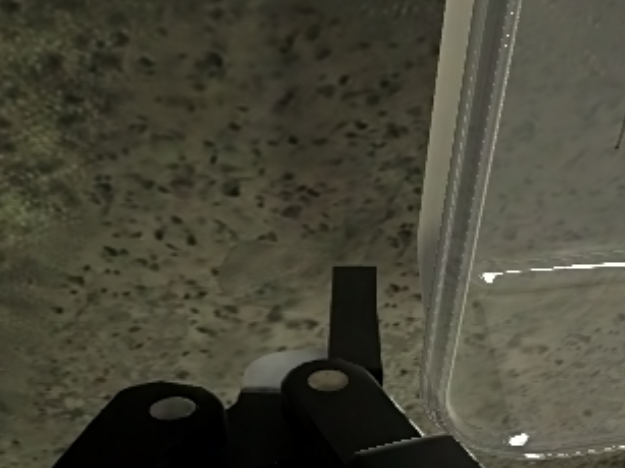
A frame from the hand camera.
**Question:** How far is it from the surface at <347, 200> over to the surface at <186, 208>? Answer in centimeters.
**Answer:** 4.4

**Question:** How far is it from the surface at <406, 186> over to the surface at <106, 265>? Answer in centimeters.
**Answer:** 8.7

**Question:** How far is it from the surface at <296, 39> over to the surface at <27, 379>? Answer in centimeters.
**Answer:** 14.8

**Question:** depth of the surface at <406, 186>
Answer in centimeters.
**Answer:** 27.6

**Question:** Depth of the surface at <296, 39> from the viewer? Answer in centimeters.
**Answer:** 23.6

